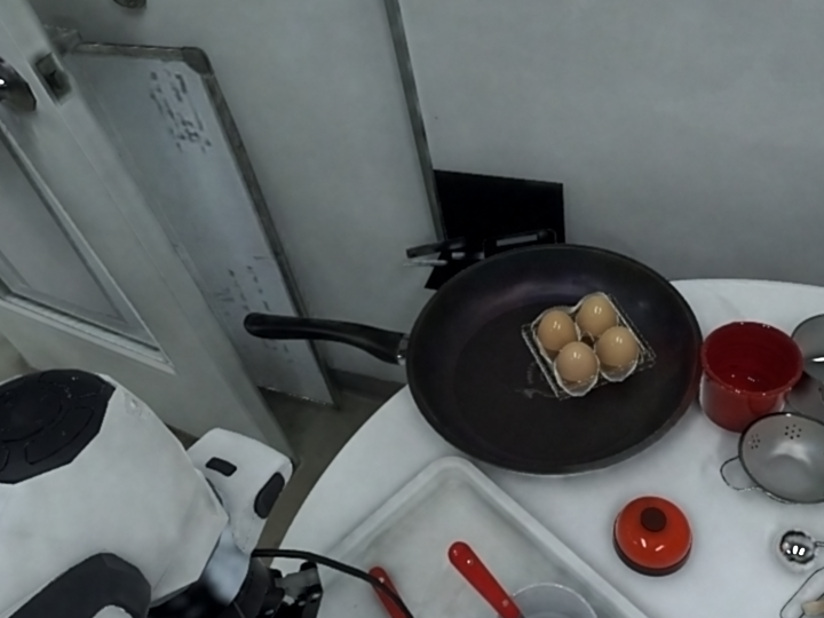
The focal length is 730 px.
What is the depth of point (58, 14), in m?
1.160
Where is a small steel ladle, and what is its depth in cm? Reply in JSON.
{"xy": [789, 544], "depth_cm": 63.2}
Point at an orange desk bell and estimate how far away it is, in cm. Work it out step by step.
Location: (664, 545)
Edge pixels: (652, 495), (652, 576)
Size in the image = 576 - 495 = 81 px
Real size ~ 7.1 cm
Distance from the camera = focal length * real size / size in the image = 730 * 7.1 / 81 = 64.0 cm
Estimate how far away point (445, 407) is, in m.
0.802
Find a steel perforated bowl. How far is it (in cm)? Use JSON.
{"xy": [794, 481], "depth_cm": 68.4}
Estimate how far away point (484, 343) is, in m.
0.857
